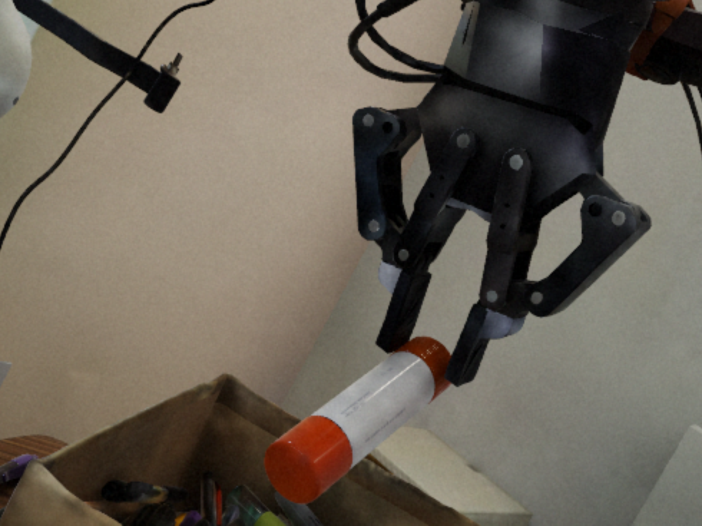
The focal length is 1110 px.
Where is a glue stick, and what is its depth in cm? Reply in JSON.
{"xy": [373, 424], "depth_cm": 45.1}
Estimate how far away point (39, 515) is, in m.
0.417
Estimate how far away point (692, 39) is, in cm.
49.6
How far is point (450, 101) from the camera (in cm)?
47.7
